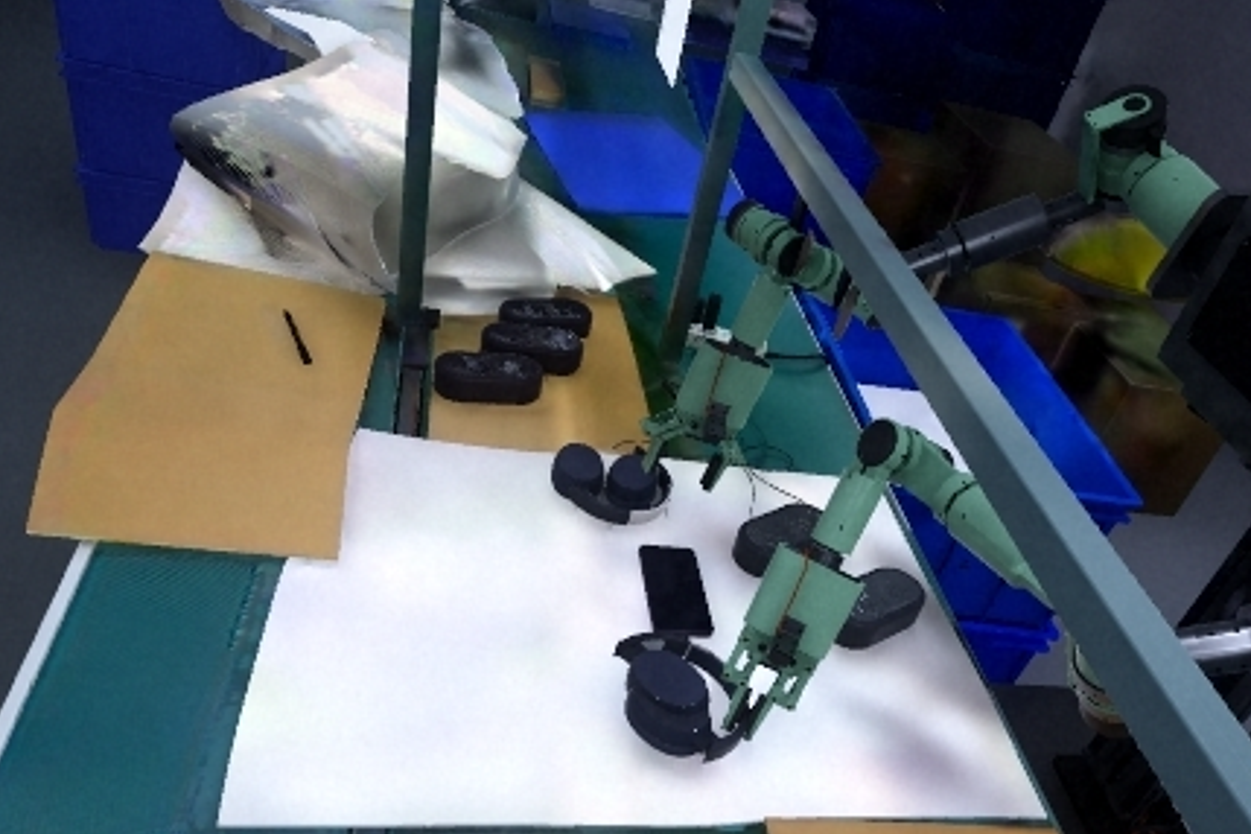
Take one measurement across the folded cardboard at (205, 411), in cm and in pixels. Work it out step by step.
True size ≈ 35.6 cm
Edge pixels: (70, 387), (352, 439)
Size in the image = √((352 − 70)² + (439 − 387)²) = 287 px
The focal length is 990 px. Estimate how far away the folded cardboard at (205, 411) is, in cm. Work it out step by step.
Distance from the camera = focal length × true size ÷ size in the image = 990 × 35.6 ÷ 287 = 122.8 cm
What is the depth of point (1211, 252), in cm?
124.1
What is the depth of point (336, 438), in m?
1.33
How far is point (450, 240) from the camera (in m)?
1.88
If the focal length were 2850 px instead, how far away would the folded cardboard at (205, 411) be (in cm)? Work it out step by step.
Distance from the camera = focal length × true size ÷ size in the image = 2850 × 35.6 ÷ 287 = 353.5 cm
